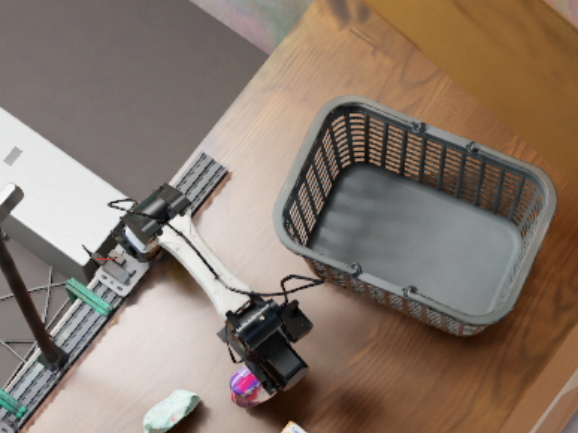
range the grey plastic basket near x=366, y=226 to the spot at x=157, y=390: 0.47 m.
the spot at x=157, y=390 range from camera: 4.52 m.
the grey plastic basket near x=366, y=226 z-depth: 4.57 m.
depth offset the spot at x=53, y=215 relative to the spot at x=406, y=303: 0.75 m.
